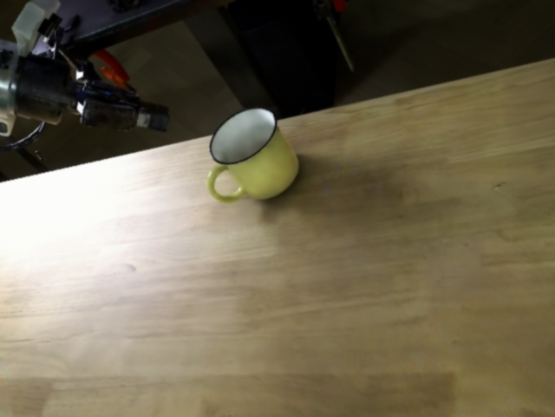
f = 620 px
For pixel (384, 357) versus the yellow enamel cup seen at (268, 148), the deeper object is the yellow enamel cup seen at (268, 148).
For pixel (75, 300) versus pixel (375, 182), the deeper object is pixel (75, 300).
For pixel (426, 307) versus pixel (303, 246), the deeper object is pixel (303, 246).
